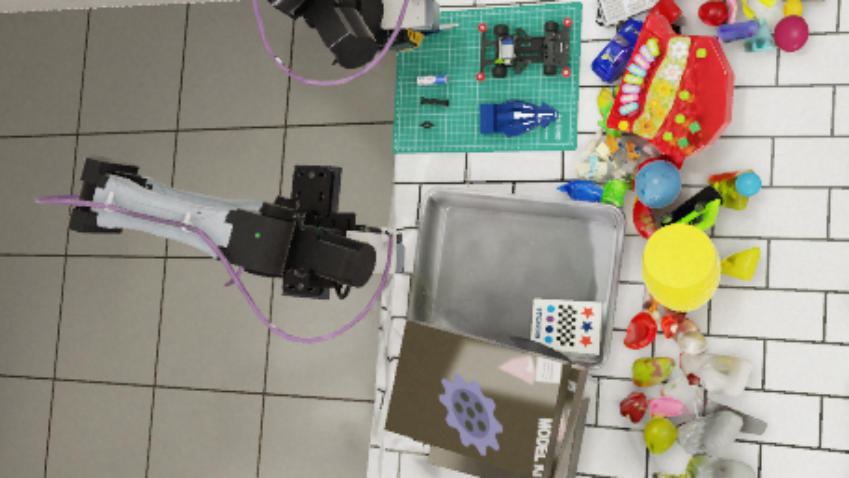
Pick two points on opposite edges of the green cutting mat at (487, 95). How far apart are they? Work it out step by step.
True span: about 22.1 cm
Edges: (486, 7), (489, 152)
Span in pixels = sqrt((489 - 486)^2 + (152 - 7)^2) = 145 px
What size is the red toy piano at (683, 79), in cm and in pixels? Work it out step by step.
True span: about 15.9 cm
Edges: (658, 148), (701, 35)
Span in pixels = sqrt((701 - 658)^2 + (148 - 35)^2) = 121 px
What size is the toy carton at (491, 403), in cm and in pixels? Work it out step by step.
True span: about 23.4 cm
Edges: (394, 377), (560, 422)
Span in pixels = sqrt((560 - 394)^2 + (422 - 377)^2) = 172 px
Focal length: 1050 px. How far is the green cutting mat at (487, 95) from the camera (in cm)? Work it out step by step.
Depth = focal length * true span / span in pixels = 1050 * 22.1 / 145 = 160.0 cm
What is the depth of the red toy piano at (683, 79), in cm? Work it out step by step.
Depth = focal length * true span / span in pixels = 1050 * 15.9 / 121 = 138.0 cm
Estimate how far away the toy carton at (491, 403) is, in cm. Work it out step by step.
Depth = focal length * true span / span in pixels = 1050 * 23.4 / 172 = 142.8 cm
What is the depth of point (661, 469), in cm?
143.1
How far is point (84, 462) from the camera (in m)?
2.742
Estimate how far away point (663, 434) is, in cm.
141.0
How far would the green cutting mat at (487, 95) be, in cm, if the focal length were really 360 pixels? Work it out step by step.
Depth = focal length * true span / span in pixels = 360 * 22.1 / 145 = 54.9 cm
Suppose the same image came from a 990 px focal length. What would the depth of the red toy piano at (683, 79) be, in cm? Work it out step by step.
Depth = focal length * true span / span in pixels = 990 * 15.9 / 121 = 130.1 cm
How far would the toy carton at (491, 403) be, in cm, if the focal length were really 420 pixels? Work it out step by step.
Depth = focal length * true span / span in pixels = 420 * 23.4 / 172 = 57.1 cm
